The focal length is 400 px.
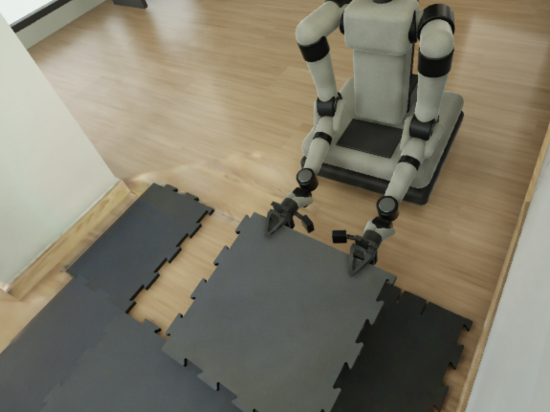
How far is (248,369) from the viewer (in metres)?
1.044

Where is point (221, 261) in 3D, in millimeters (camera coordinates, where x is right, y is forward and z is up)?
(-162, 1229, -167)

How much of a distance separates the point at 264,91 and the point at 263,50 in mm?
407

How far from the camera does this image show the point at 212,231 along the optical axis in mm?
1518

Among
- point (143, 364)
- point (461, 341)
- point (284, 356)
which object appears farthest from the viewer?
point (143, 364)

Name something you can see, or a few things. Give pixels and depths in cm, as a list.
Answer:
- dark rubber tile (158, 216): 159.5 cm

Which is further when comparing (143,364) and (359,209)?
(359,209)

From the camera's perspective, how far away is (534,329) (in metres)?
0.493

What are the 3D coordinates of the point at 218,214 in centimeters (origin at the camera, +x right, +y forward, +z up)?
(-21.8, 156.8, -3.3)

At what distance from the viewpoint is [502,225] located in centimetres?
131.3

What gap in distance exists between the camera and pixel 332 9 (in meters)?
1.185

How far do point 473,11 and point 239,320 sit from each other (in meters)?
2.102

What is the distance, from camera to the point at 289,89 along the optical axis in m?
2.012

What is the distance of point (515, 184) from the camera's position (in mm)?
1407

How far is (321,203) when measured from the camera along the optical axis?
4.957 ft

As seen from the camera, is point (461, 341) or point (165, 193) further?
point (165, 193)

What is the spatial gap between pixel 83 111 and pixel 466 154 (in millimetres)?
1933

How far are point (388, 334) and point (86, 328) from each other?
95.5 cm
